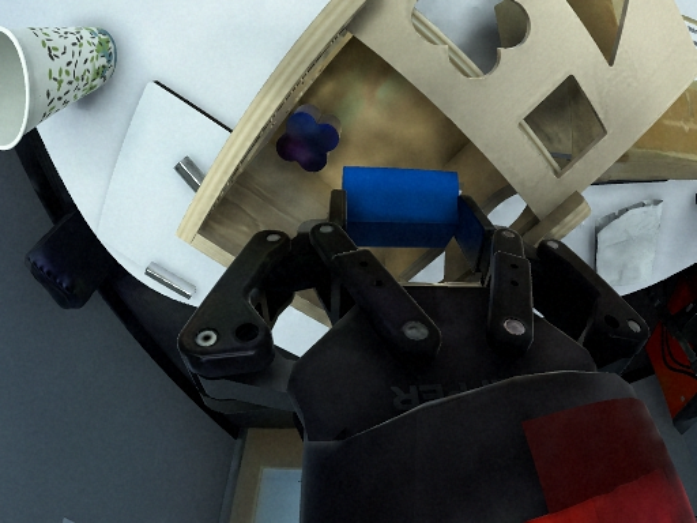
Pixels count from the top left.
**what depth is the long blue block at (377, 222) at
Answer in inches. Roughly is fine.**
Roughly 6 in

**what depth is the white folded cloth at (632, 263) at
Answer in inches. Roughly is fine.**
Roughly 12 in

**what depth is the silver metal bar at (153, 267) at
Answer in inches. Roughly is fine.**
Roughly 13 in

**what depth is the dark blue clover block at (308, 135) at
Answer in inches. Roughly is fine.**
Roughly 9 in

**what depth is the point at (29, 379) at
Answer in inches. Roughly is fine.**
Roughly 34 in

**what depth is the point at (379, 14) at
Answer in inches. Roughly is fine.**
Roughly 4 in

